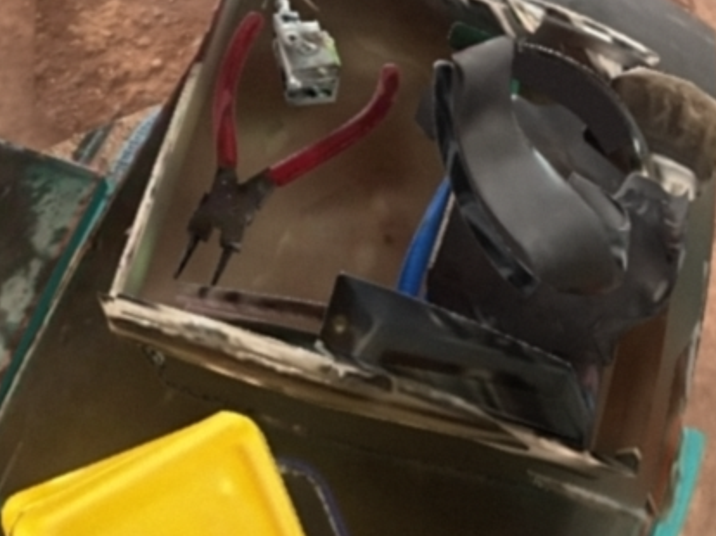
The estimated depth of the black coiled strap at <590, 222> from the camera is 10.6 inches.
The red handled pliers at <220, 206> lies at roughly 12.1 inches from the camera.
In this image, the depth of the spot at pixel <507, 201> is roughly 11.1 inches.
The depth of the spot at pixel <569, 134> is 14.0 inches.
